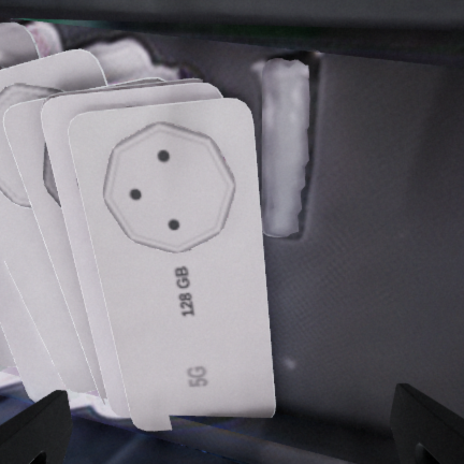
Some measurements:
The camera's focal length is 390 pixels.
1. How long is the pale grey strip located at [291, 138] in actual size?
About 71 mm.
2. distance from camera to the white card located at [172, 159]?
About 162 mm.
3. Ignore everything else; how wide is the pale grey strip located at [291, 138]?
About 19 mm.
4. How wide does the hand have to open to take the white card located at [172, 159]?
About 76 mm.
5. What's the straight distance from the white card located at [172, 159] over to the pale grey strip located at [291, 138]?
About 49 mm.
